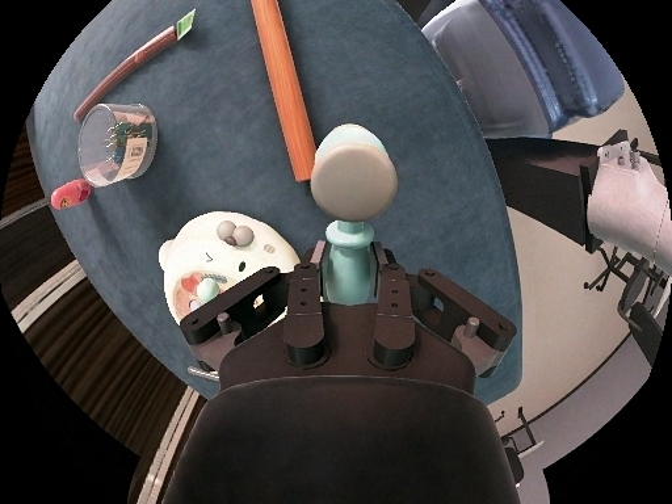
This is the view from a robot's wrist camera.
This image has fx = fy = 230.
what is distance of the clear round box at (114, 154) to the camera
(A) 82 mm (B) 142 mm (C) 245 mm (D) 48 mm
B

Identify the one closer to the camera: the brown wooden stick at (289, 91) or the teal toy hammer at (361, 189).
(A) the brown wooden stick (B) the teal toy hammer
B

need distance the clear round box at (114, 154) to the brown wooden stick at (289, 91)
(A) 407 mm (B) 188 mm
B

